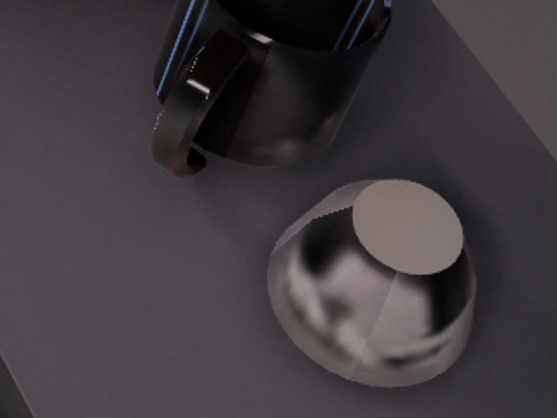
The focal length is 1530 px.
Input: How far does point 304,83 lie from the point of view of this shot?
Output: Point 304,83 sits 585 millimetres from the camera.
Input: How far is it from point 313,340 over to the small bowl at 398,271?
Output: The Euclidean distance from point 313,340 to the small bowl at 398,271 measures 45 millimetres.
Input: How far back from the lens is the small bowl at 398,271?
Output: The camera depth at the small bowl at 398,271 is 558 millimetres.
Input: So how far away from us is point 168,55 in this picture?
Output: Point 168,55 appears at a camera distance of 614 millimetres.
